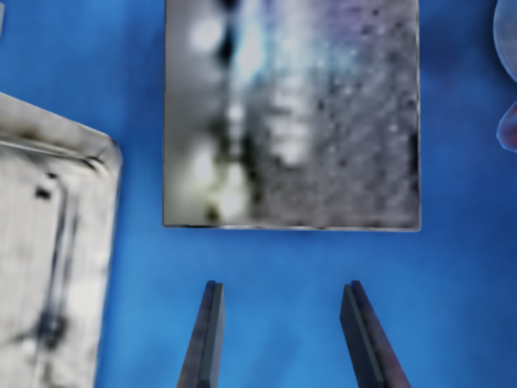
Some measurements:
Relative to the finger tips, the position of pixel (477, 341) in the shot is lower.
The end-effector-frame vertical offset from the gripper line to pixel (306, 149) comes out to 6.5cm up.
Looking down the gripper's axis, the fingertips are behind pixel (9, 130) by 1.4cm.
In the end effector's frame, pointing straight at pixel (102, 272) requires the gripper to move down.
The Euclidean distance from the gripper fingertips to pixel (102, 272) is 10.8cm.
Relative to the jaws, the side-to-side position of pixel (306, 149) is 0.8cm to the right.
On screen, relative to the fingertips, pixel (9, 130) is higher.
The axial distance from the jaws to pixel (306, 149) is 1.4cm.
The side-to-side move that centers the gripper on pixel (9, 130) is 10.4cm to the left.
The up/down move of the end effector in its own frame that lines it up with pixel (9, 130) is 7.2cm up.
